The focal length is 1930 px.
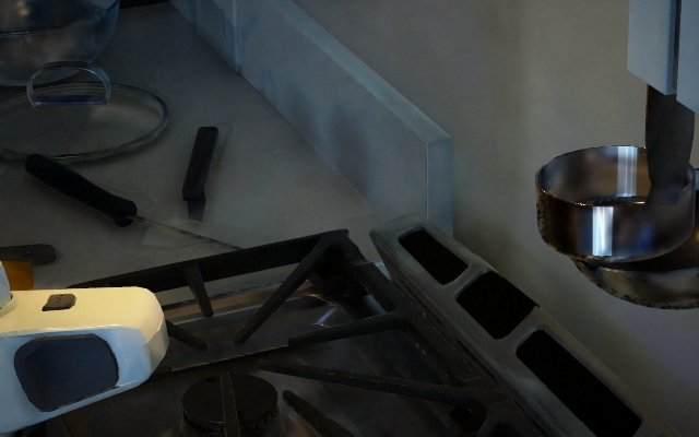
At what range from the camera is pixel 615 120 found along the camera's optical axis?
1207 mm

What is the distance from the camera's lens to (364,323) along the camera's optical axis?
51.74 inches

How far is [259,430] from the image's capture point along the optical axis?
127.9 cm

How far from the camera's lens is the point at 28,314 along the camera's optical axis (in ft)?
2.072

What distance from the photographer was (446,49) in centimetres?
143.6

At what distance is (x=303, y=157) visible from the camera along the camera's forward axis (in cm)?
168.3

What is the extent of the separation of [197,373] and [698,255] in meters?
0.802

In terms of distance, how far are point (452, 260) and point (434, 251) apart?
0.025m

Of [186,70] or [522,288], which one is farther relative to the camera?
[186,70]

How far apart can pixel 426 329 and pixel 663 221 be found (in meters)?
0.711

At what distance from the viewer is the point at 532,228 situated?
4.436 ft

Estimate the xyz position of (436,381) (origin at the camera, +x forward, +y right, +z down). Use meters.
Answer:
(1.319, 0.059, 0.112)

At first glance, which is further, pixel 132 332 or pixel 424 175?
pixel 424 175

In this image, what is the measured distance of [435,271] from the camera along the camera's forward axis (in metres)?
1.361

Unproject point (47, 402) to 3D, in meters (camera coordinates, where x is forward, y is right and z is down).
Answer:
(0.615, -0.096, 0.059)

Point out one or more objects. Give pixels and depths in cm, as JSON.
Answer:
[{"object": "small hanging ladle", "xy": [583, 207], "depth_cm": 59.7}, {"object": "glass lid", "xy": [73, 111], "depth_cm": 172.2}, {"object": "black handled utensil", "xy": [127, 213], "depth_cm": 155.7}, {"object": "small knife", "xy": [202, 145], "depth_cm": 167.5}]

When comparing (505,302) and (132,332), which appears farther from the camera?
(505,302)

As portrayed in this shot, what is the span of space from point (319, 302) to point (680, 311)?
354mm
